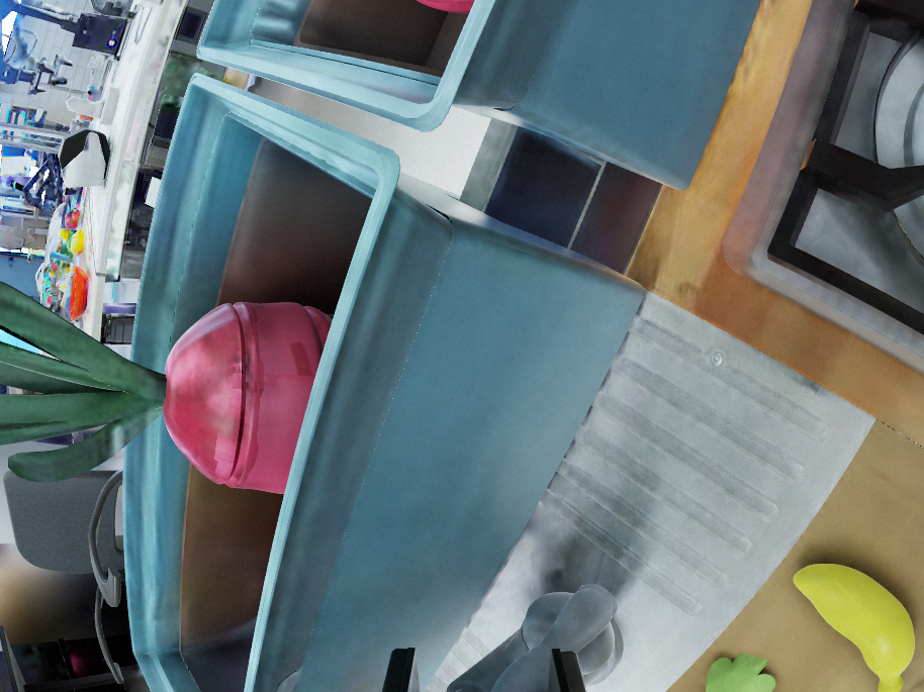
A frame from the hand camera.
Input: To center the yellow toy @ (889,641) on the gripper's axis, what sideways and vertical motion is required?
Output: The gripper should go 19.4 centimetres to the right and 5.2 centimetres down.
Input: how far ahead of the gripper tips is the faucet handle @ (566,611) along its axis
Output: Approximately 2.8 centimetres.
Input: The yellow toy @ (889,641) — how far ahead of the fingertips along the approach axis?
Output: 3.6 centimetres or so.
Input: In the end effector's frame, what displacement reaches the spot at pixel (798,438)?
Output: Measured from the fingertips in the end effector's frame, the spot at pixel (798,438) lies 11.5 centimetres to the right, 6.1 centimetres up and 3.6 centimetres forward.
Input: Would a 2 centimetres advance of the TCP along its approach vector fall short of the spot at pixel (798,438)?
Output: yes
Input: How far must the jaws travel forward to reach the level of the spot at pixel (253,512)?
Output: Something like 5.0 centimetres.
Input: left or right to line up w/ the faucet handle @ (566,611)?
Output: It's right for the faucet handle @ (566,611).
